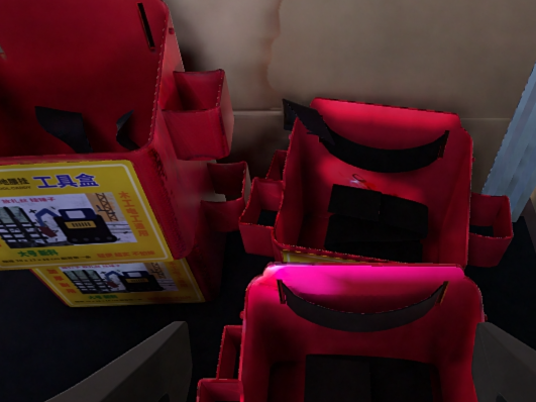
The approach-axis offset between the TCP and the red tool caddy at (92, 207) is 0.183 metres.
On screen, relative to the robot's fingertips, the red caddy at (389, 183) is higher.
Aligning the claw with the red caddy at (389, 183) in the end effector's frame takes 0.059 metres right and 0.099 metres down.
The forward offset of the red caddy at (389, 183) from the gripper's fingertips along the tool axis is 0.333 metres.
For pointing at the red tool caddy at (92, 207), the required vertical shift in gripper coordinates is down.
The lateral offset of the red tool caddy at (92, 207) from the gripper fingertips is 0.150 metres left.
